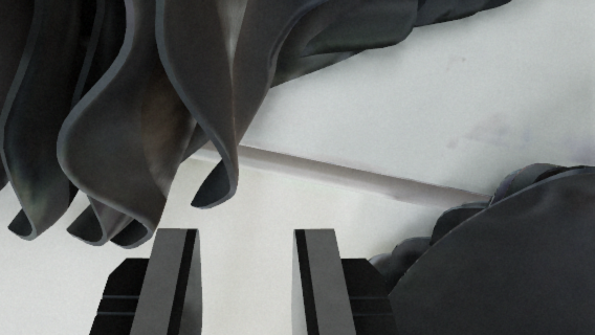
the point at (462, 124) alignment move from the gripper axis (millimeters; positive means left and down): [-75, 35]
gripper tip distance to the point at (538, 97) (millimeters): 185
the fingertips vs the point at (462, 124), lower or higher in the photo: lower
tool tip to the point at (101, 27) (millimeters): 51
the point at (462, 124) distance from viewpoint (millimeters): 278
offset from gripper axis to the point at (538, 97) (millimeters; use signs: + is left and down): [-102, 27]
